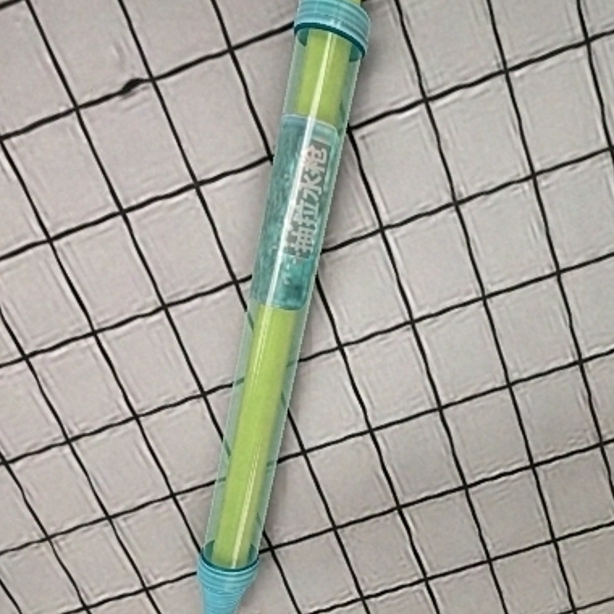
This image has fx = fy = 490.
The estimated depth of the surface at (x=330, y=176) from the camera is 22.4 centimetres.
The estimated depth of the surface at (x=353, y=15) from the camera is 21.3 centimetres.
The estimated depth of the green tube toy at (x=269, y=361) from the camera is 22.7 centimetres.
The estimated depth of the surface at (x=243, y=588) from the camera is 24.1 centimetres.
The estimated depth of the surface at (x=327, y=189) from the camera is 22.4 centimetres.
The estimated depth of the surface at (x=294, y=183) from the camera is 21.9 centimetres.
